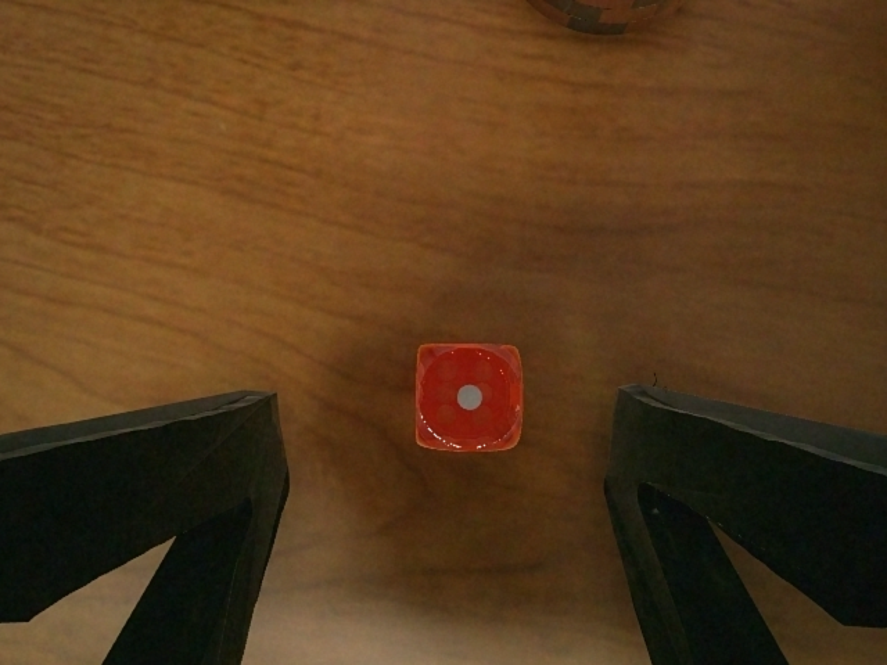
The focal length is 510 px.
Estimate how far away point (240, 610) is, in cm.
6.1
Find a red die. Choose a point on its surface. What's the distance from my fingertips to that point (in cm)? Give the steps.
Where the fingertips would meet: at (444, 429), depth ≈ 7.7 cm
Red die: at (451, 376), depth ≈ 7.5 cm
Forward = object depth - fingertip depth = 7.5 - 7.7 = -0.2 cm
Right of the fingertips ≈ 0.1 cm
Down from the fingertips ≈ -0.8 cm
Distance = sqrt(forward^2 + right^2 + down^2) = sqrt((-0.2)^2 + 0.1^2 + (-0.8)^2) = 0.8 cm
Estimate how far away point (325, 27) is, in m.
0.096
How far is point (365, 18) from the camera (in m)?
0.096
